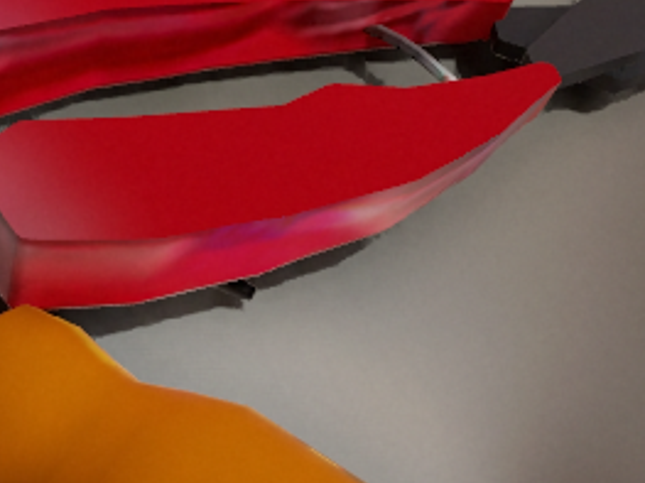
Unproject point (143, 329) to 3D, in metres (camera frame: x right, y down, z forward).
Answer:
(-0.024, 0.012, 0.172)

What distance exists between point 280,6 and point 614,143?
0.06 metres

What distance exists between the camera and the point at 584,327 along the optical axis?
185 millimetres

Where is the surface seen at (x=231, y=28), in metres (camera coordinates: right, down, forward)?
(-0.013, -0.030, 0.181)

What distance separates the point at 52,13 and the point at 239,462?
0.213 feet

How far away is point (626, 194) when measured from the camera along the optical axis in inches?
7.71

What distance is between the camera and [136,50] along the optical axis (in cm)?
17.9

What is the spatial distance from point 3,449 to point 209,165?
42 mm

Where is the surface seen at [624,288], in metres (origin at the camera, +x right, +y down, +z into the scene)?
(0.042, 0.006, 0.189)

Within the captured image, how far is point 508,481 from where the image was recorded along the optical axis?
17.3 centimetres

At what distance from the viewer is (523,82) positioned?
18.2cm

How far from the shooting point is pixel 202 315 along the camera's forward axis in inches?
6.87

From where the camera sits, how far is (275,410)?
0.17 m

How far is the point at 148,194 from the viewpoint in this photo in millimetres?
154

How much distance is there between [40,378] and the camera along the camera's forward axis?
146 millimetres
